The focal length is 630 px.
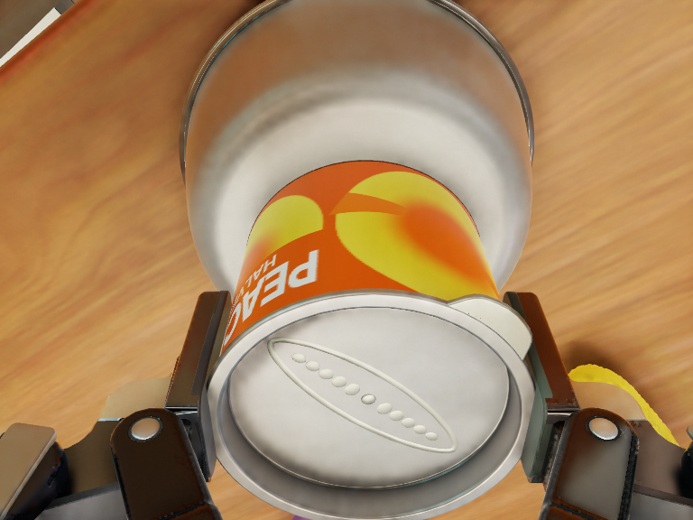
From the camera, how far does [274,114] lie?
155 mm

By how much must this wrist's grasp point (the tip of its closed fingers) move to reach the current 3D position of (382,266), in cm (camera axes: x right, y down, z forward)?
(0.2, -1.1, -3.9)

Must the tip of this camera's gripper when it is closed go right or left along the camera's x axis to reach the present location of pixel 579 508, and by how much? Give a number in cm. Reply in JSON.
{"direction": "right", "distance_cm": 2.9}

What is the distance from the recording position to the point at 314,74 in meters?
0.15

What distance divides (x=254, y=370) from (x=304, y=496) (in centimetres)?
3.5

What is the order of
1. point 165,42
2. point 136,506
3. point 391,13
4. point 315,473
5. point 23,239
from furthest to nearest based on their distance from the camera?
point 23,239 > point 165,42 > point 391,13 > point 315,473 > point 136,506

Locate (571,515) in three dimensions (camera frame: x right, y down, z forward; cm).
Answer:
(3.1, 3.6, 8.8)

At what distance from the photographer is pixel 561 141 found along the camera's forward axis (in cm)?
21.3

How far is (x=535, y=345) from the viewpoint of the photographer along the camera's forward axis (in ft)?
0.42

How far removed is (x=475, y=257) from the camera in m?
0.14

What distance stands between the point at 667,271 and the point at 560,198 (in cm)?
5.7

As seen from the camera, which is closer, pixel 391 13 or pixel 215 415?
pixel 215 415

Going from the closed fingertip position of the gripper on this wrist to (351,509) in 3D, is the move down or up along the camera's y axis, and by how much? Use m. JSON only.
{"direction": "down", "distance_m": 0.044}

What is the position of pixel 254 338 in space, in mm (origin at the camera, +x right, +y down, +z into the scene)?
(-16, 14, 113)

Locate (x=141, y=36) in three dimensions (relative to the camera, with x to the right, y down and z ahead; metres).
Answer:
(-0.062, -0.068, 0.192)

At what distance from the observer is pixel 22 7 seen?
0.837ft

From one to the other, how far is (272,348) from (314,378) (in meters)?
0.01

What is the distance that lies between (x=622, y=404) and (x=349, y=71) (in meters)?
0.10

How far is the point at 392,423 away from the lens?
0.14 metres

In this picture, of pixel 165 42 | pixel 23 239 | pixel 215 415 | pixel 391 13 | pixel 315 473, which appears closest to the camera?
pixel 215 415

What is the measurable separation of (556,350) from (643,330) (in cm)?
15.6

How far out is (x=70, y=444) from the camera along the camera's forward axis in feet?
0.97

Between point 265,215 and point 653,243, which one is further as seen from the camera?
point 653,243

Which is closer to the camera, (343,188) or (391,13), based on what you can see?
(343,188)

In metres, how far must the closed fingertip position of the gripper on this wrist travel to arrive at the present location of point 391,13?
0.08

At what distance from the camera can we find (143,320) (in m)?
0.25

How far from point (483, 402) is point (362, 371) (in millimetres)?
27
